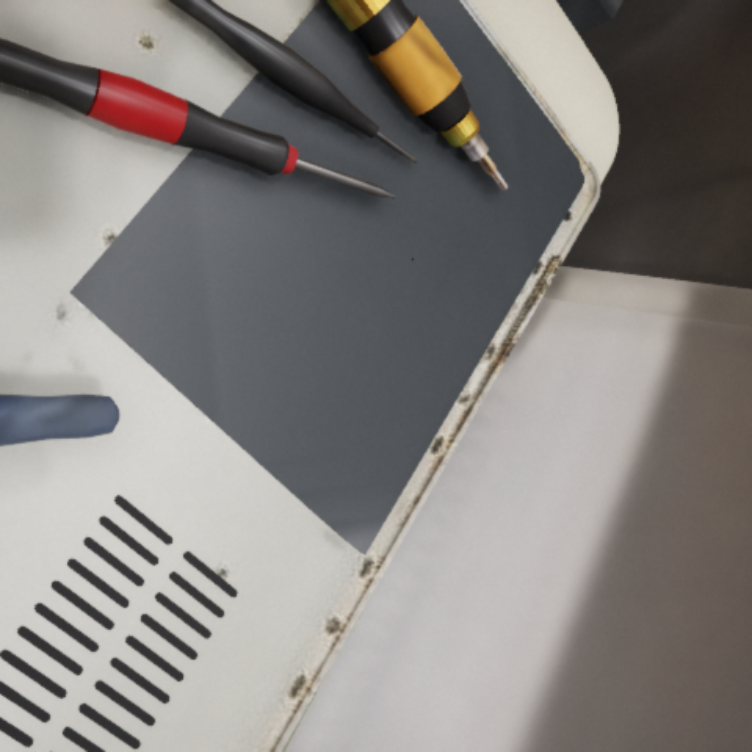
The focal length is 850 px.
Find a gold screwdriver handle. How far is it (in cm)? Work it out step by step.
Location: (430, 80)
Edge pixels: (381, 75), (433, 36)
Size in the image = sqrt((433 - 381)**2 + (75 - 36)**2) = 65 px
True size ~ 2.0 cm
Depth = focal length * true size / size in the image = 850 * 2.0 / 65 = 26.2 cm
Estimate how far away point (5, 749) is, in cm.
21.8
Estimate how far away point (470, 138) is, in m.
0.295
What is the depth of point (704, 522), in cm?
24.8
